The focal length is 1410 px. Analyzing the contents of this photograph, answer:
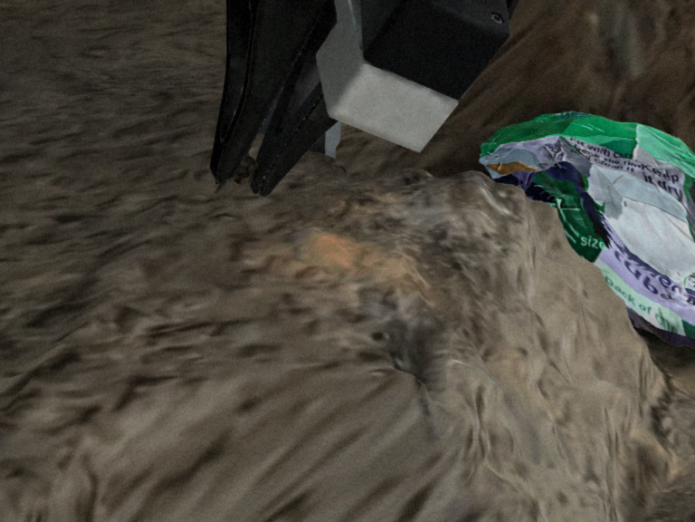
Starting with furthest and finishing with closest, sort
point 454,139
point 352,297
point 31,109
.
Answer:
point 454,139 → point 31,109 → point 352,297

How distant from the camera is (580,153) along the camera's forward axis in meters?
0.958

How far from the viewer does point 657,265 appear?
912 mm

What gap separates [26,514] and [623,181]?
0.548 metres

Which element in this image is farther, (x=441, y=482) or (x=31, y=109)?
(x=31, y=109)

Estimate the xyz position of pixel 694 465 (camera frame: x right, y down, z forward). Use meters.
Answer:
(0.191, 0.113, 0.778)

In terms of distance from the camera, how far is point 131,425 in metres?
0.562

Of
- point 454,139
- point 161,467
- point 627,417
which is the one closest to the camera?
point 161,467

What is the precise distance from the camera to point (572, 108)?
42.03 inches

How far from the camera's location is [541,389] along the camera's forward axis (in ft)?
2.342

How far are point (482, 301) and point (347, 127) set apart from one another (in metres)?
0.373

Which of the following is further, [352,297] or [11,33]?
[11,33]

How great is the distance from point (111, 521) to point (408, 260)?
22.0 cm

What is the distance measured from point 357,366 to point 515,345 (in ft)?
0.414

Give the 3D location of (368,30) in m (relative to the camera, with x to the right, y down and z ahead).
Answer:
(0.005, -0.058, 0.357)

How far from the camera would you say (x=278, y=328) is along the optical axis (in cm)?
63.5

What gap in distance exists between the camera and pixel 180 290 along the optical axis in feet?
2.176

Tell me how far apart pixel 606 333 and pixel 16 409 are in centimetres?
39.1

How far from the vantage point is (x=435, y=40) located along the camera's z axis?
34.9cm

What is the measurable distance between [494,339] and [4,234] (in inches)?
10.21

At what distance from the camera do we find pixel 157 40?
41.12 inches

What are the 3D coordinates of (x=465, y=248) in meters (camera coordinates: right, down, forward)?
(0.062, -0.006, 0.742)

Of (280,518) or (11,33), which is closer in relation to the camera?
(280,518)
